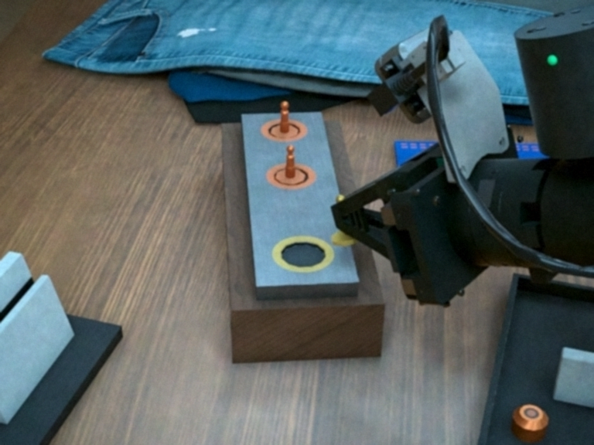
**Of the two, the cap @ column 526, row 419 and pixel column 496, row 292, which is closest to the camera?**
cap @ column 526, row 419

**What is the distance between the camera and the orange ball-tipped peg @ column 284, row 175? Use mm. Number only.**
744

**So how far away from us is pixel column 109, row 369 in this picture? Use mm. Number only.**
654

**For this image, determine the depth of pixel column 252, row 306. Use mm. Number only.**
638

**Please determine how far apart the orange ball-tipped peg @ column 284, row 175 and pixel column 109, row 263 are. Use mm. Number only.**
142

